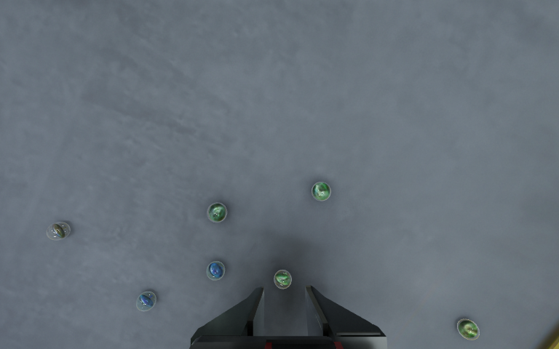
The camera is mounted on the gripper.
Prompt: Let me know the depth of the clear olive marble at [55, 229]. Report lengths in millimeters. Number only.
Response: 180

Prompt: Estimate depth: the green marble at [474, 332]. Report lengths in millimeters. Number only.
Response: 196

Prompt: What distance is the dark blue marble at [143, 305] from the camera at in millimeters? Number only.
Response: 189

Prompt: I'm wondering how far the clear olive marble at [55, 229] is from the green marble at [474, 332]. Report lengths in millimeters. Number only.
Response: 322

Prompt: Looking at this photo, what's the depth of point [421, 48] in millimeters? Number only.
Response: 173

Prompt: Say the depth of point [2, 282]. Report lengths in millimeters. Number only.
Response: 200

